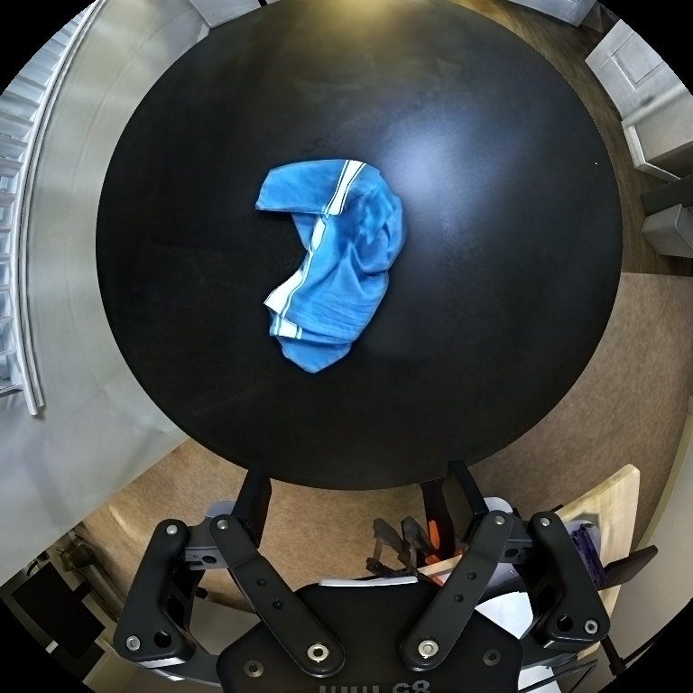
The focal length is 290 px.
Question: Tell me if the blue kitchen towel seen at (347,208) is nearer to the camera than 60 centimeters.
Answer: yep

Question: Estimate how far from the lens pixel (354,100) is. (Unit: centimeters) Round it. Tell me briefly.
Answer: Around 36 centimeters.

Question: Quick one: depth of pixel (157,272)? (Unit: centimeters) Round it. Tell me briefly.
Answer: 44 centimeters or so.

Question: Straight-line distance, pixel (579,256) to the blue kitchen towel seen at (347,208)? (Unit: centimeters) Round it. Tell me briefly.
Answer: Best guess: 38 centimeters.

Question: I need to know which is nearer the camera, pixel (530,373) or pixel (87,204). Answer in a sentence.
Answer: The closer one is pixel (530,373).

